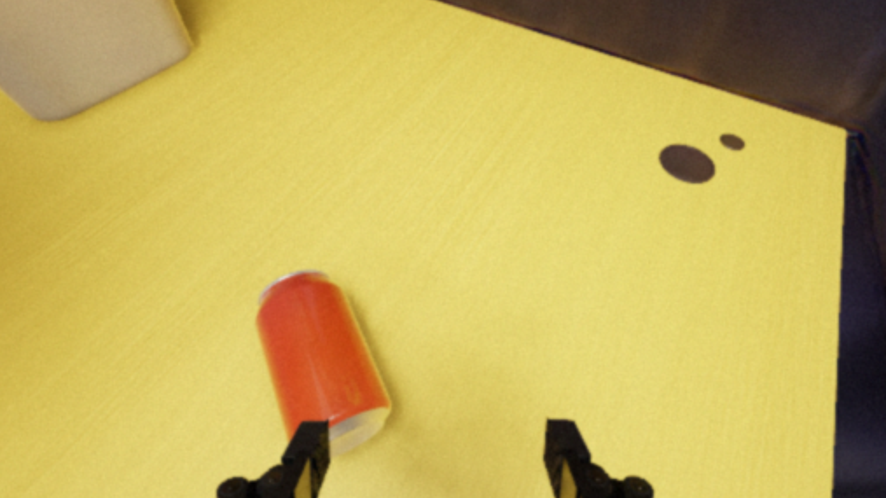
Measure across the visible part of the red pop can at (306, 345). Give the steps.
Physical size ≈ 12.5 cm
Edges: (278, 278), (351, 449)
Size in the image = √((351 - 278)² + (449 - 278)²) = 186 px
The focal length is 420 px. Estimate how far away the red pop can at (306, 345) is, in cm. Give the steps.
Distance = focal length · physical size / size in the image = 420 · 12.5 / 186 = 28.2 cm
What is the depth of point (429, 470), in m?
0.283
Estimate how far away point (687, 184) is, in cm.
43.5
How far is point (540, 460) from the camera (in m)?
0.287
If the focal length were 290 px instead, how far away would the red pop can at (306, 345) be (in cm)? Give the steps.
Distance = focal length · physical size / size in the image = 290 · 12.5 / 186 = 19.5 cm
